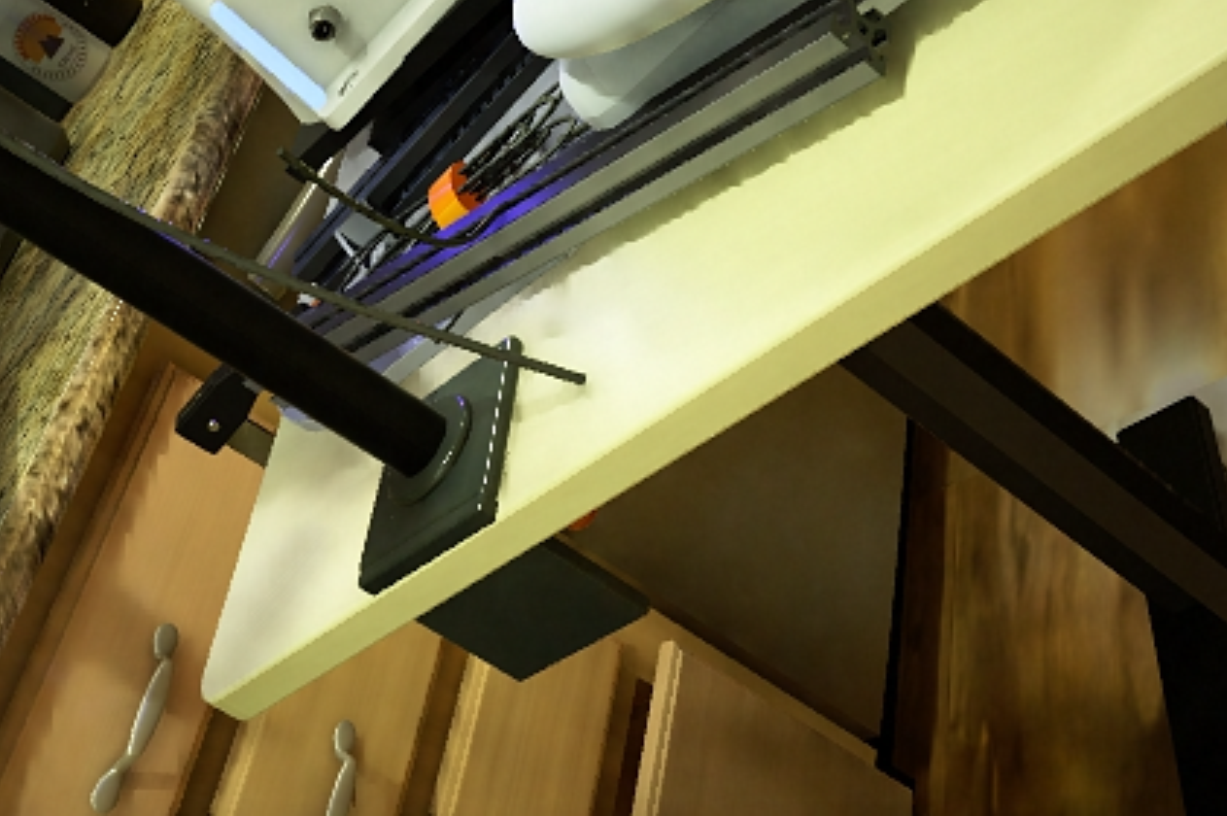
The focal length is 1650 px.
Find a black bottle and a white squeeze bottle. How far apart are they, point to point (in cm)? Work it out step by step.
Black bottle: pixel (100, 18), depth ≈ 182.2 cm
White squeeze bottle: pixel (71, 51), depth ≈ 178.3 cm
Difference across the image ≈ 4.6 cm
Depth difference = 182.2 - 178.3 = 3.9 cm
Distance = √(difference across the image² + depth difference²) = √(4.6² + 3.9²) = 6.0 cm
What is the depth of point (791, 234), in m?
0.562
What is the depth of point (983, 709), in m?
1.529
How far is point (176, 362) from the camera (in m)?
1.174
